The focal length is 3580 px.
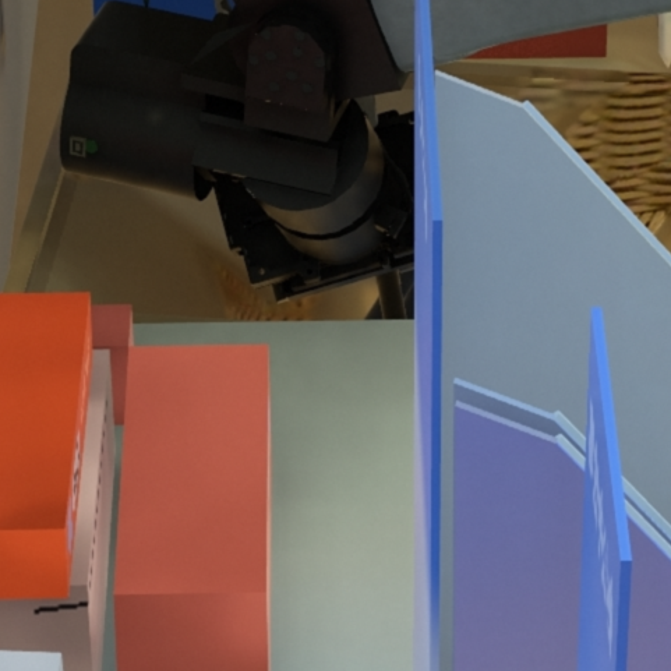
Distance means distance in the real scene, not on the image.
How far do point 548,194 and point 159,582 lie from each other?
1.284 feet

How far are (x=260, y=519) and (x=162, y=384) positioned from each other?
0.289 ft

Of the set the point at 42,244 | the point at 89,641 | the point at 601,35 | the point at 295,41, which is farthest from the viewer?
the point at 601,35

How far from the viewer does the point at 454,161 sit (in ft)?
2.844

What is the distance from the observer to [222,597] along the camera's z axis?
1220 millimetres

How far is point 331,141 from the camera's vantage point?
1.440m

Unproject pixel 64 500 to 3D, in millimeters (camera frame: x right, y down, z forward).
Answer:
(-91, 55, 1206)

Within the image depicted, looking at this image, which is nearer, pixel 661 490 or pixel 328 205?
pixel 661 490

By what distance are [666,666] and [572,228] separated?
13.5cm

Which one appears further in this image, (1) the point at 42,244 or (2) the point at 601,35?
(2) the point at 601,35

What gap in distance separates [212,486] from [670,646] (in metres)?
0.503

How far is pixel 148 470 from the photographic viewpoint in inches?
50.19

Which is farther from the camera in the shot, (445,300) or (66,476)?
(66,476)

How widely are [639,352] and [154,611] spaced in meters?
0.368

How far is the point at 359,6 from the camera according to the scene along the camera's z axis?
4.551 feet

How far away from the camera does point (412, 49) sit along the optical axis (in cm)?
139.5

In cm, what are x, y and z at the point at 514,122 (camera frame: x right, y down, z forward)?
(4.3, -5.1, 85.8)

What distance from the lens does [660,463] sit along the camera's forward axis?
2.995ft

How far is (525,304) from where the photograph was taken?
2.917 feet

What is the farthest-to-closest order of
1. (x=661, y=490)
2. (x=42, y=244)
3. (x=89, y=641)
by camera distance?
1. (x=42, y=244)
2. (x=89, y=641)
3. (x=661, y=490)

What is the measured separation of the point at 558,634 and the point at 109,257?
839 millimetres

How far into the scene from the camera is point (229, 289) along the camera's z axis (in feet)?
5.419

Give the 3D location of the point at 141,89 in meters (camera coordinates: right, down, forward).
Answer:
(-0.079, -0.100, 1.458)
